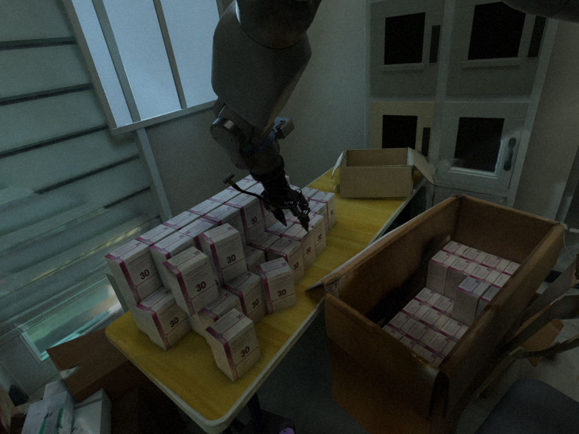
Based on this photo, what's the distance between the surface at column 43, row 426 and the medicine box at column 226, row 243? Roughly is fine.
63cm
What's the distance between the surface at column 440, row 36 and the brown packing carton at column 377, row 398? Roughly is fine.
104cm
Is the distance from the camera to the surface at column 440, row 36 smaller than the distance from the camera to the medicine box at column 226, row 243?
No
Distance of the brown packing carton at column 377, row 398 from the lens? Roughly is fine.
62cm
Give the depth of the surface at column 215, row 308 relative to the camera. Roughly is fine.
58cm
